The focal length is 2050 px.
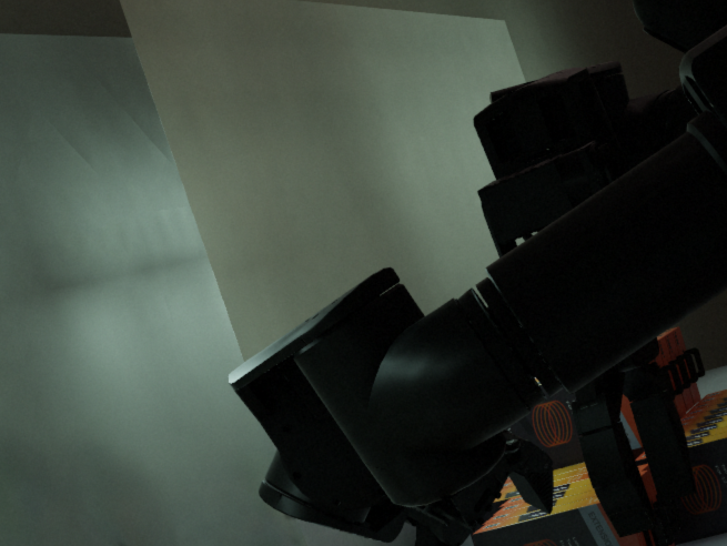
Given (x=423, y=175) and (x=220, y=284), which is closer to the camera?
(x=220, y=284)

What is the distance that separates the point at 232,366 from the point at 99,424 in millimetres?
285

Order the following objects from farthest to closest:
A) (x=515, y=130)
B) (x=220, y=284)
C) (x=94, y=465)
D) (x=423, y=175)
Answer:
(x=423, y=175), (x=220, y=284), (x=94, y=465), (x=515, y=130)

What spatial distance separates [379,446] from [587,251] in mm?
167

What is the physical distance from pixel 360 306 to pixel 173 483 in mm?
710

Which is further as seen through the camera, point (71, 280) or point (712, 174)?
point (71, 280)

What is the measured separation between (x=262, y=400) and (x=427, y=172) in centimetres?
210.4

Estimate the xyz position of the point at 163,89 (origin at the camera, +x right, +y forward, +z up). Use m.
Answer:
(-0.242, 2.486, 0.223)

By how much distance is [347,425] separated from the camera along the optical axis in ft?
3.817

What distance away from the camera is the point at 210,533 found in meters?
1.848

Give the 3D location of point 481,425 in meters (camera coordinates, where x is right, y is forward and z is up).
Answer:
(0.064, 1.118, -0.083)

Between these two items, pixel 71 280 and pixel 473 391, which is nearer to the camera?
pixel 473 391

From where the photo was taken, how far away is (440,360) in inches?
43.63

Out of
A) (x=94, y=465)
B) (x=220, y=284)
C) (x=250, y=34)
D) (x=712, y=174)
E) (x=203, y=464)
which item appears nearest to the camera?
(x=712, y=174)

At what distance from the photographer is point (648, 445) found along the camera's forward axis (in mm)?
1466

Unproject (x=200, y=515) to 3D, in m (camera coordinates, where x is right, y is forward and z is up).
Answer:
(-0.146, 1.841, -0.217)

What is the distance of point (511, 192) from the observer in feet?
4.640

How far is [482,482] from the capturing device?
1517mm

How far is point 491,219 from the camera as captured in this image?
1.423m

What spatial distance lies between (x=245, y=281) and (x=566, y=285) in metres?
1.454

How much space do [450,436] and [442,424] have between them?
0.035 ft

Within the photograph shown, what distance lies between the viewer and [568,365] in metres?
1.102

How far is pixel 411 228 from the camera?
3157mm
